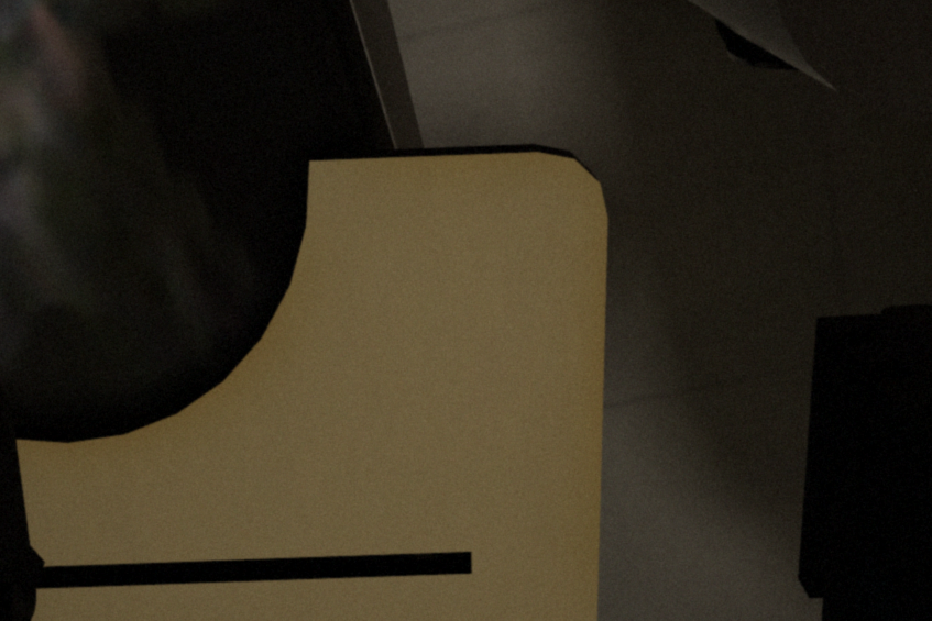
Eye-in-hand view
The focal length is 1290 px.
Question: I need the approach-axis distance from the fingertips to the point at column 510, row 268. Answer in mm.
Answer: 41

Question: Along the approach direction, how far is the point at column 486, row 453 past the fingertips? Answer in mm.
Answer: 41

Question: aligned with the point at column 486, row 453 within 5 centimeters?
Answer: yes

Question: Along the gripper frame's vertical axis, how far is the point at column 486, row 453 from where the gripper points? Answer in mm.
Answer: down: 20

